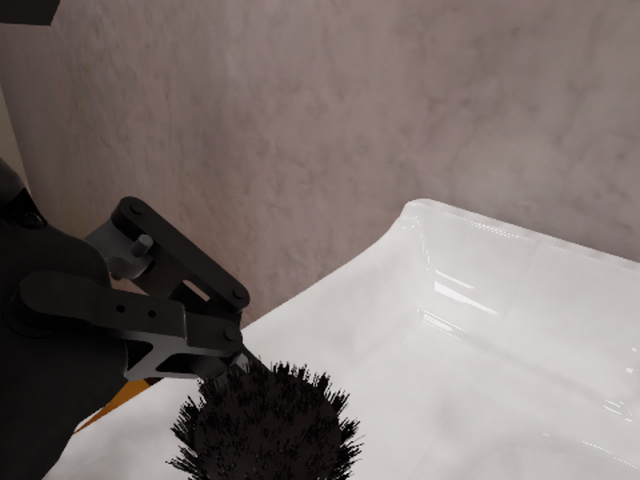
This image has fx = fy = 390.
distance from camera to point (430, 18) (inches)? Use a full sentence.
The estimated depth of point (430, 18) from the camera is 14 inches.
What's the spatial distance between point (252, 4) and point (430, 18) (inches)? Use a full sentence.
The direct distance between point (252, 4) and point (430, 18) works out to 9 inches.
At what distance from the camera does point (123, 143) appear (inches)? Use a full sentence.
The range from the camera to point (123, 143) is 32 inches.
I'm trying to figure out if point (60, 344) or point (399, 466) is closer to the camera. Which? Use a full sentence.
In the comparison between point (60, 344) and point (399, 466), the closer to the camera is point (60, 344).
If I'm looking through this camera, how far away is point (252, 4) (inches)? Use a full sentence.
The camera is separated from point (252, 4) by 19 inches.
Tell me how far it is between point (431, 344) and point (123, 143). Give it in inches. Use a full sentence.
Between point (431, 344) and point (123, 143), the distance is 30 inches.
